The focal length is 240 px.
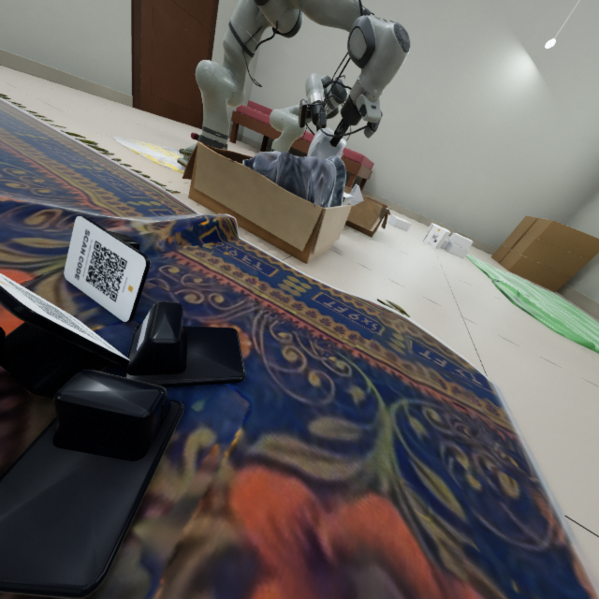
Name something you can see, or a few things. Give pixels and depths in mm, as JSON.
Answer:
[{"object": "black stand", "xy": [159, 334], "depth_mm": 259}, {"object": "box", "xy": [433, 241], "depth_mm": 1938}]

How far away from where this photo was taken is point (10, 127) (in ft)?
2.578

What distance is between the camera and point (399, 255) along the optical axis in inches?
50.07

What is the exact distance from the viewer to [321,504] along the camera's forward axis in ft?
0.780

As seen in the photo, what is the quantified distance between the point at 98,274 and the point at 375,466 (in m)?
0.438

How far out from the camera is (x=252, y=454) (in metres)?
0.253

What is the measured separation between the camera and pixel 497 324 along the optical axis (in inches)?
35.96

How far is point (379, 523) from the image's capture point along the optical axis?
0.242 m

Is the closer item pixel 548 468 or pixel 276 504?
pixel 276 504

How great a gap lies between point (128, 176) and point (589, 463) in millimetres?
1351

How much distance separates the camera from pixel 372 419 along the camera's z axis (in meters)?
0.343

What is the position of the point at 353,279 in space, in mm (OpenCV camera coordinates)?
(172, -64, 768)

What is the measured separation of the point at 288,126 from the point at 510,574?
179.9 cm

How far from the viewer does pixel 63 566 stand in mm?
153

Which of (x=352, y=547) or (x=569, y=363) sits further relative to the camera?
(x=569, y=363)

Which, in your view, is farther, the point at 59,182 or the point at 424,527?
the point at 59,182

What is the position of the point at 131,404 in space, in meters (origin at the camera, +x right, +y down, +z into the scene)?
(-0.136, 0.085, 0.194)

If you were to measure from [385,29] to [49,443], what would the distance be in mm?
1029
